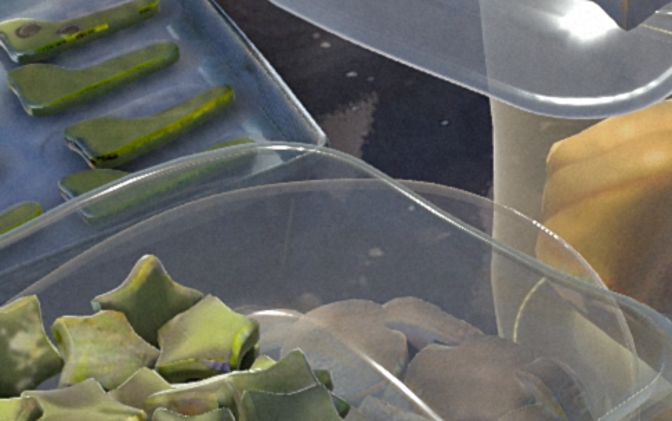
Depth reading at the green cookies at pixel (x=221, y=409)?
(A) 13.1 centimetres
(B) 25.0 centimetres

(B) 25.0 centimetres

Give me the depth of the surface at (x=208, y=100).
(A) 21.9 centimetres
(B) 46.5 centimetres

(B) 46.5 centimetres

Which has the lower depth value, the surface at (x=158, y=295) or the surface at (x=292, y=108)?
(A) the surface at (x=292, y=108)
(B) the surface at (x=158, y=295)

(B) the surface at (x=158, y=295)

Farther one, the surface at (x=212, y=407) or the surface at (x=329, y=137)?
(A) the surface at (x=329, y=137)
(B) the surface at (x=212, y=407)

(A) the surface at (x=329, y=137)

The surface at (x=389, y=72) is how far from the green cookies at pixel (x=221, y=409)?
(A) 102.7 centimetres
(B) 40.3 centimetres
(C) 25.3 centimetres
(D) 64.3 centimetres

(C) 25.3 centimetres

